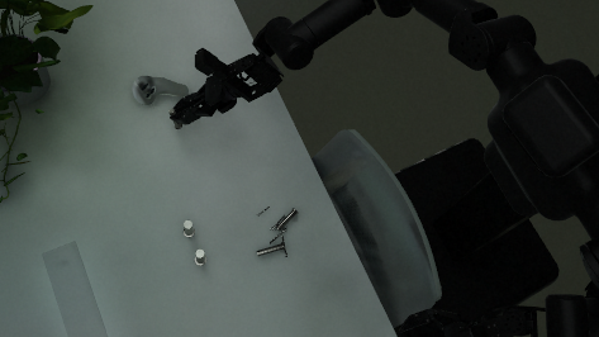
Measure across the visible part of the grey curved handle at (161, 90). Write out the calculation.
Real size ≈ 13.5 cm
Opposite edges: (131, 90), (188, 90)
Size in pixels = 188 - 131 = 57 px
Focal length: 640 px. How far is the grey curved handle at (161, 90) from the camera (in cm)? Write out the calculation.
Distance = focal length * real size / size in pixels = 640 * 13.5 / 57 = 151.6 cm
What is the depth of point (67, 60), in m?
1.59
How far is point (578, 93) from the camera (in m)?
1.14
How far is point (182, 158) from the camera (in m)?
1.55
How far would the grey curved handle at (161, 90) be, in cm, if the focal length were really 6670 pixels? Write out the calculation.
Distance = focal length * real size / size in pixels = 6670 * 13.5 / 57 = 1579.7 cm
